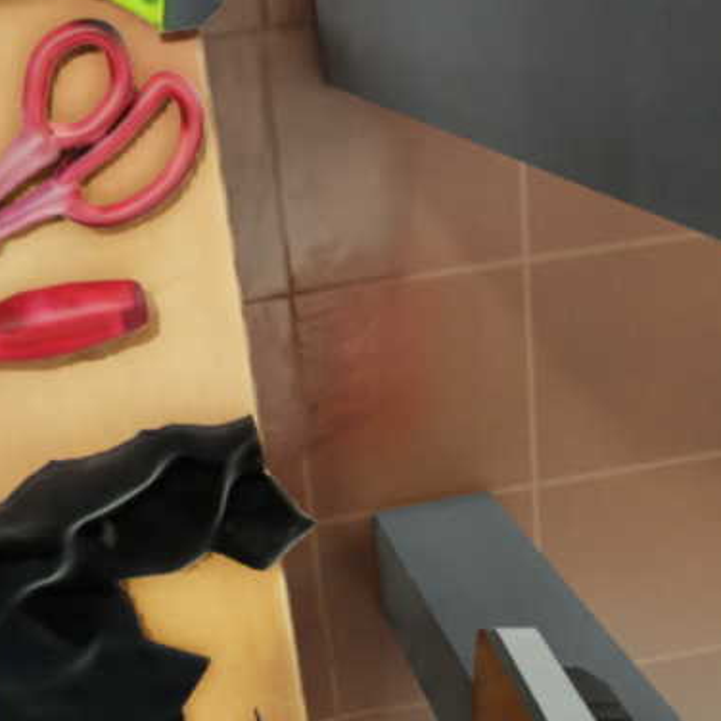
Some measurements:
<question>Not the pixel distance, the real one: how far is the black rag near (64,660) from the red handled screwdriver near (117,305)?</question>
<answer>Around 159 millimeters.</answer>
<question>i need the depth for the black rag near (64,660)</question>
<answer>That's 510 millimeters.</answer>
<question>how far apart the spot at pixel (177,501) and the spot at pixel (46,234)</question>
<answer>I'd say 123 millimeters.</answer>
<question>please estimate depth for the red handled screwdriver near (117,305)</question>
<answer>Estimated at 476 millimeters.</answer>
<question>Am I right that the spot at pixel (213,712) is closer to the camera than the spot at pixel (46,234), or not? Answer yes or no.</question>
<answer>no</answer>
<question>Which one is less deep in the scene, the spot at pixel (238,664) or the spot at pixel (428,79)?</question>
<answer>Pretty sure it's the spot at pixel (238,664).</answer>
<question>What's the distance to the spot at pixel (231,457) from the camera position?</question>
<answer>514 millimeters.</answer>
